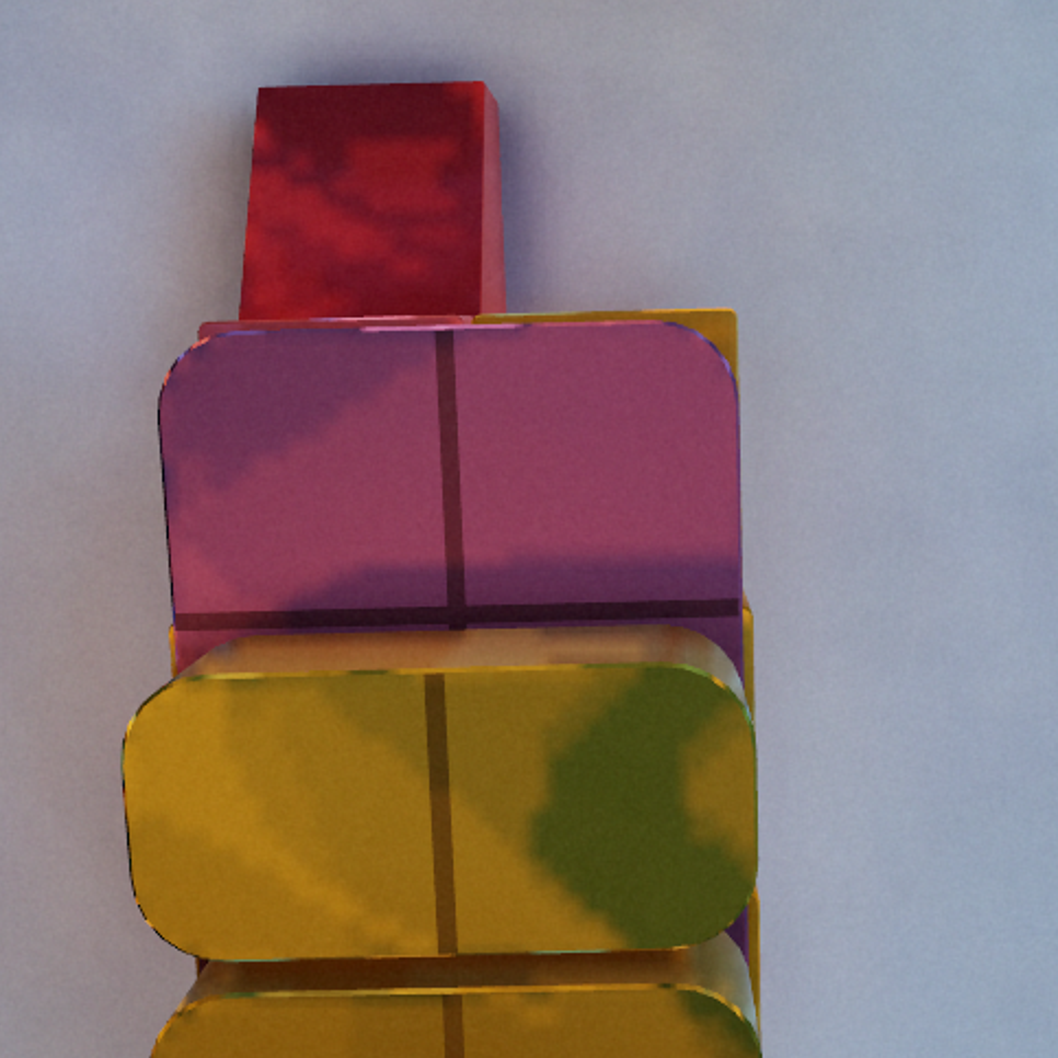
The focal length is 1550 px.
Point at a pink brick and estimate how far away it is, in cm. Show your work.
Location: (277, 421)
Edge pixels: (162, 385), (740, 385)
Size in pixels = 740 - 162 = 578 px
Real size ~ 5.9 cm
Distance from the camera = focal length * real size / size in pixels = 1550 * 5.9 / 578 = 15.8 cm
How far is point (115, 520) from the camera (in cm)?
23.8
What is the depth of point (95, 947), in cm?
24.9
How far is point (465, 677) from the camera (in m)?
0.144
